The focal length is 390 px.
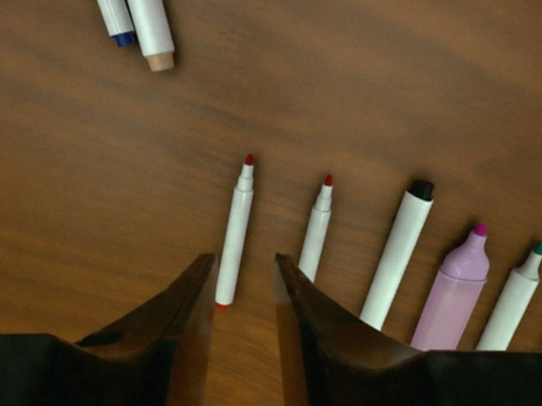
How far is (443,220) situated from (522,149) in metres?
0.048

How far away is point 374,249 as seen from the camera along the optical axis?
8.33 inches

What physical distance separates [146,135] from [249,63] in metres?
0.058

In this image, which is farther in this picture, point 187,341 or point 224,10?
point 224,10

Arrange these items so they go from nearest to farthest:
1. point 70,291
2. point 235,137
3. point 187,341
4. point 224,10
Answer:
point 187,341 < point 224,10 < point 235,137 < point 70,291

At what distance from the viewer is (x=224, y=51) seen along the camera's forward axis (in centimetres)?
16.8

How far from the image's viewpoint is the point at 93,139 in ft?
0.597

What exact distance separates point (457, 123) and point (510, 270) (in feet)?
0.304

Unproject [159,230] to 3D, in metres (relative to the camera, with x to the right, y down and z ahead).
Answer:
(-0.058, 0.014, 0.203)

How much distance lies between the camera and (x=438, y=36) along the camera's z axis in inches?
6.61

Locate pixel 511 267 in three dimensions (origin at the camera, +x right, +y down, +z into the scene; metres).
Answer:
(0.130, 0.035, 0.219)

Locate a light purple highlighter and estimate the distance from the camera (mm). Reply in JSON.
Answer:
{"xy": [457, 310], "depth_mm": 212}

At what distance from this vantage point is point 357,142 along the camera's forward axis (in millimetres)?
186

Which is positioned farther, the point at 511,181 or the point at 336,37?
the point at 511,181

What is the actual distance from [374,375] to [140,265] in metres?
0.185

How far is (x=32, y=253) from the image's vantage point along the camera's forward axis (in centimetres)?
20.7

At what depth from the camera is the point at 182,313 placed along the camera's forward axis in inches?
3.48

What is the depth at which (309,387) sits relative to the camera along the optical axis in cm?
7.8
